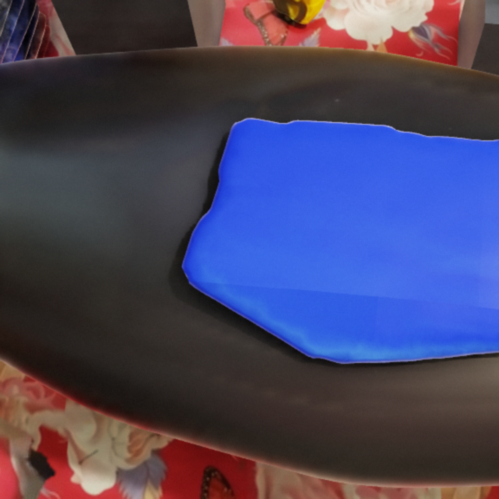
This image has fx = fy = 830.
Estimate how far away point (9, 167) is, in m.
0.65
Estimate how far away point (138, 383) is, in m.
0.62
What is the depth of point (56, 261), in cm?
62.7
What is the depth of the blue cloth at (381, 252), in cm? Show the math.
Physical size ≈ 17.8 cm
Endpoints: (375, 362), (390, 126)
Size in pixels = √((390 − 375)² + (362 − 126)²) = 236 px
Depth = focal length × physical size / size in pixels = 830 × 17.8 / 236 = 62.6 cm
